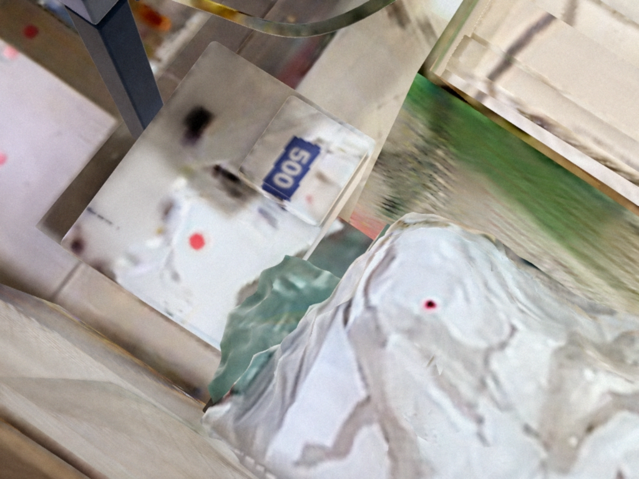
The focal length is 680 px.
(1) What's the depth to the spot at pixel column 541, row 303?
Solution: 40.9 cm
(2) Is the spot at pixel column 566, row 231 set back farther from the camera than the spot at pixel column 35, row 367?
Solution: yes
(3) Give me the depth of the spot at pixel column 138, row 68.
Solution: 58.8 cm
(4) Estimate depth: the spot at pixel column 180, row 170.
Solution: 63.6 cm
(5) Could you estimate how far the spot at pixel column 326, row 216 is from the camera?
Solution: 64.0 cm
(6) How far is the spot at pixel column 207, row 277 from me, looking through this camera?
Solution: 61.7 cm
